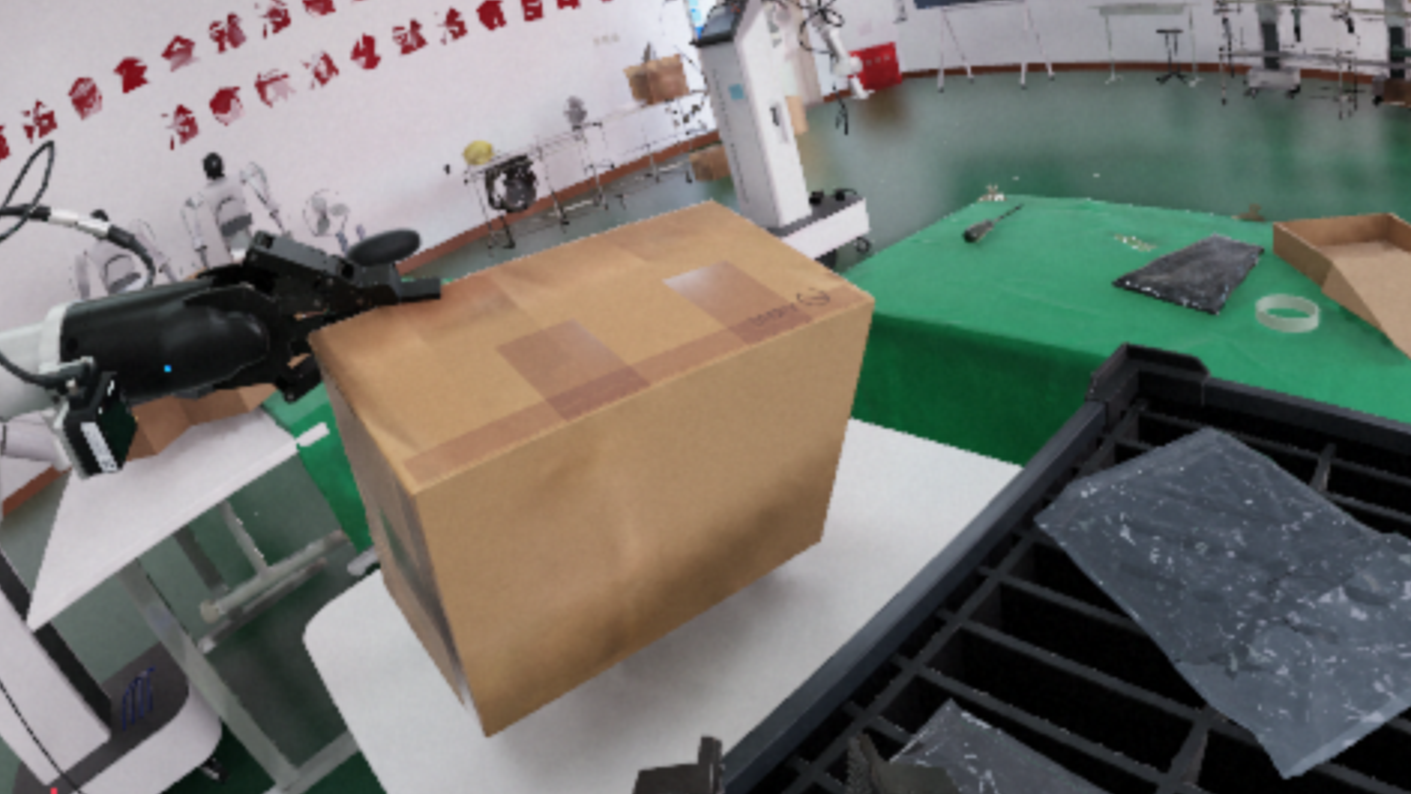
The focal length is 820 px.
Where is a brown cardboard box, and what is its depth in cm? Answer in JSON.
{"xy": [534, 501], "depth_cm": 40.4}
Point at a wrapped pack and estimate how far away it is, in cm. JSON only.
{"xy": [1223, 262], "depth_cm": 104.4}
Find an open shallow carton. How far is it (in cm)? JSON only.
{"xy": [1376, 271], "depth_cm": 86.0}
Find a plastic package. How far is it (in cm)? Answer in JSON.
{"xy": [1310, 690], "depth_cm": 28.1}
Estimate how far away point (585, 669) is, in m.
0.53
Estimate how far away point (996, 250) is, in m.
1.30
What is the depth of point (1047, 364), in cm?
99.2
